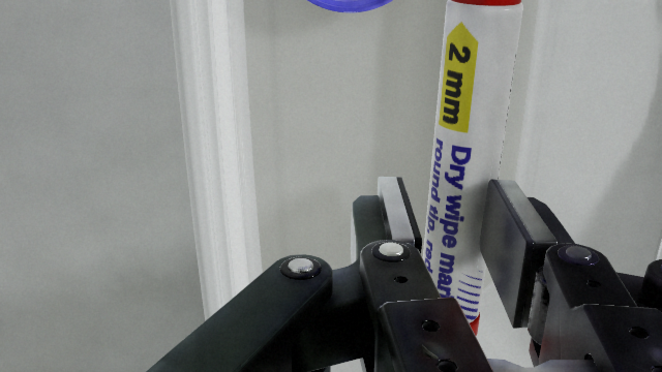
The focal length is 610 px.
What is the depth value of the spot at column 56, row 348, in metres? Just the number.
0.173
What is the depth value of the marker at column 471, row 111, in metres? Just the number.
0.152
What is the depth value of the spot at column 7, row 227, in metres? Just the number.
0.155
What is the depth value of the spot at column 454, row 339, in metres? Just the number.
0.088
